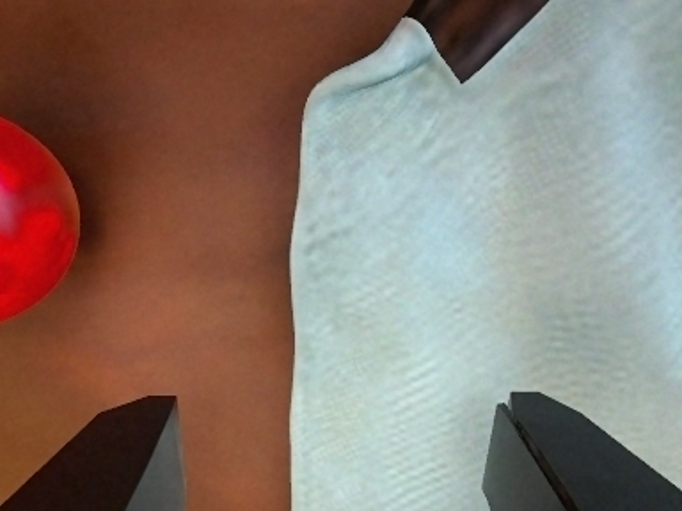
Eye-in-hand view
<question>From the viewpoint of this shot, is the spot at pixel (79, 366) under 9 in away?</question>
<answer>yes</answer>
<question>Say the depth of the spot at pixel (672, 80). (Unit: inches) Round it.</question>
<answer>3 in</answer>
<question>I'd like the distance from the camera to the spot at pixel (473, 451). (Unit: inches) Round it.</question>
<answer>4 in</answer>
<question>Is the gap between the camera and the spot at pixel (301, 307) smaller than 2.8 in?</question>
<answer>no</answer>
<question>What depth would a depth sensor at the camera report for the spot at pixel (661, 91) (inches)? Round it.</question>
<answer>3 in</answer>
<question>What's the distance from my viewpoint to the spot at pixel (663, 353) (inches)? Round it.</question>
<answer>4 in</answer>
<question>Depth estimate for the spot at pixel (251, 55), please. (Unit: inches) Round it.</question>
<answer>4 in</answer>
<question>Measure the spot at pixel (672, 80) to the spot at pixel (301, 307), straight line. (Unit: inches) Round it.</question>
<answer>3 in</answer>
